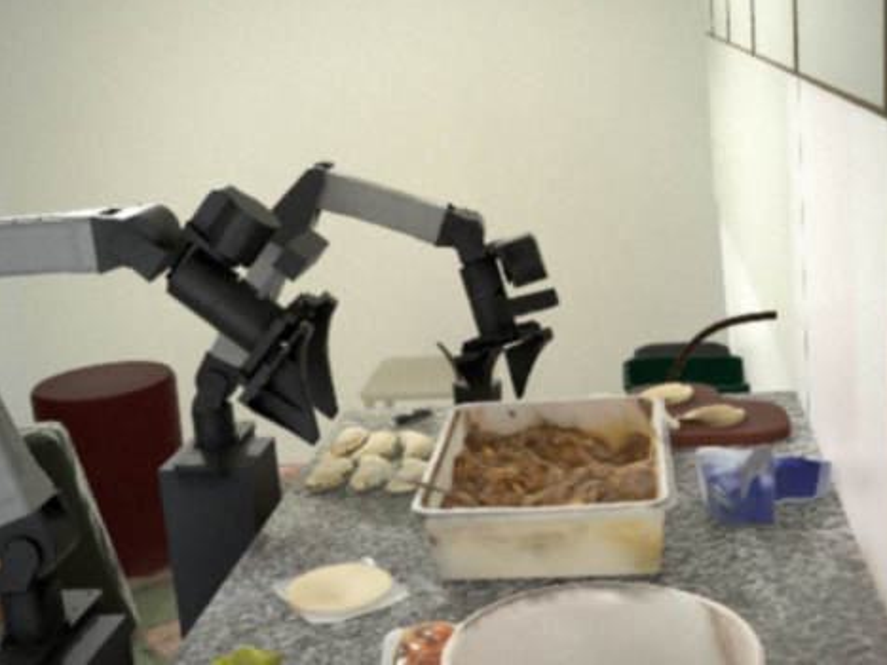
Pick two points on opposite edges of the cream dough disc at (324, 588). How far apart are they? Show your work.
True size ≈ 11.9 cm
Edge pixels: (287, 588), (390, 588)
Size in the image = 390 − 287 = 103 px
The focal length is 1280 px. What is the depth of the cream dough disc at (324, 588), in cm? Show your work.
Depth = focal length × true size ÷ size in the image = 1280 × 11.9 ÷ 103 = 147.9 cm
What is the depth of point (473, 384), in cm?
187.7
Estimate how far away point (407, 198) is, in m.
1.831
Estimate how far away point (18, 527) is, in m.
1.307
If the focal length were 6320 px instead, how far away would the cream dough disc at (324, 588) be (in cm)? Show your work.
Depth = focal length × true size ÷ size in the image = 6320 × 11.9 ÷ 103 = 730.2 cm
